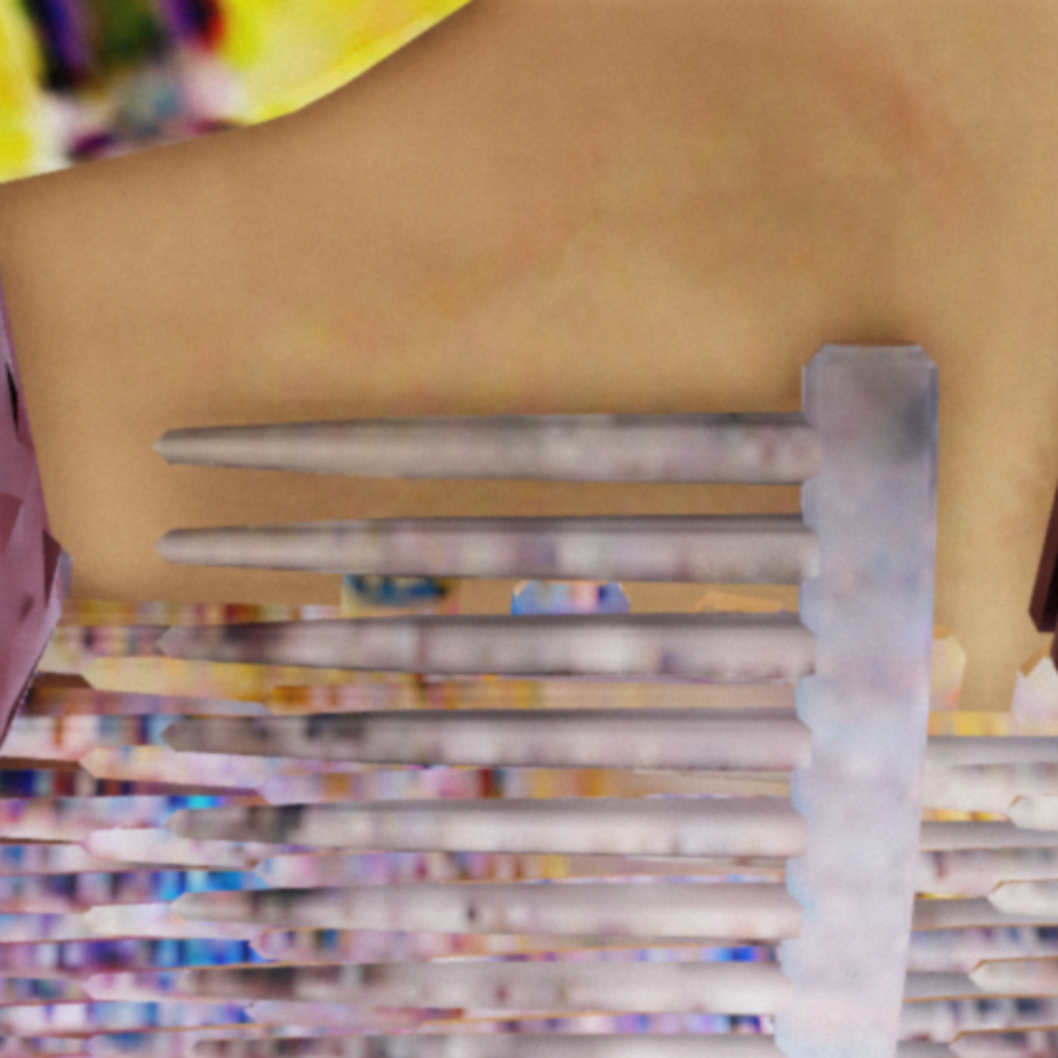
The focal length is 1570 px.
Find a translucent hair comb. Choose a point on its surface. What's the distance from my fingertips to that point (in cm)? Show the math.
Where the fingertips would meet: pixel (553, 426), depth ≈ 7.8 cm
Translucent hair comb: pixel (833, 974), depth ≈ 9.1 cm
Ahead = object depth - fingertip depth = 9.1 - 7.8 = 1.3 cm
Right of the fingertips ≈ 1.7 cm
Down from the fingertips ≈ 3.0 cm
Distance = sqrt(ahead^2 + right^2 + down^2) = sqrt(1.3^2 + 1.7^2 + 3.0^2) = 3.7 cm
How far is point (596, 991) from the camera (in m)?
0.092
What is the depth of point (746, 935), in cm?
9.0
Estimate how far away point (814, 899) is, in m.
0.089
